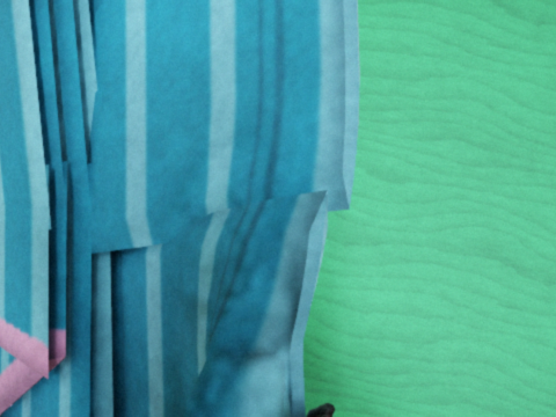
Seen from the camera, the surface at (271, 348) lies at a depth of 4 in.
Seen from the camera, the surface at (264, 190) lies at a depth of 5 in.
Seen from the camera, the surface at (163, 372) lies at a depth of 6 in.
Seen from the camera, the surface at (192, 381) lies at a depth of 5 in.
Seen from the camera, the surface at (153, 29) lies at a depth of 6 in.
Seen from the camera, the surface at (553, 323) lies at a depth of 9 in.
